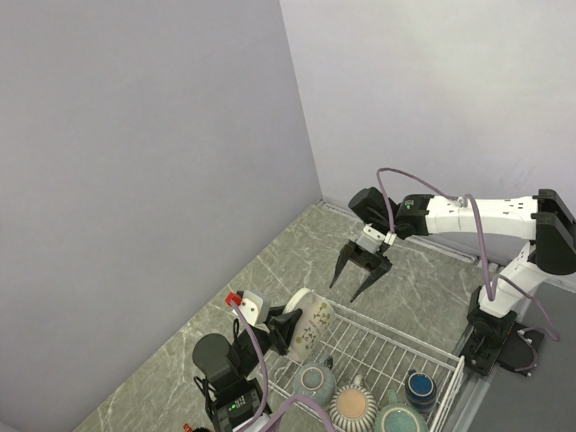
Between the small dark blue cup at (424, 388) and the white wire dish rack at (379, 335), the one that lies farther from the camera is the white wire dish rack.
Along the camera's viewing axis, point (199, 175) is 1062 mm out.
In this image, the depth of point (101, 419) is roughly 1014 mm.
Of point (454, 233) and point (54, 75), the one farther from the camera is point (454, 233).
Measured point to point, the small dark blue cup at (424, 388) and point (199, 175) are 779 mm apart.
The estimated depth of point (49, 241) from the camera is 827 mm.
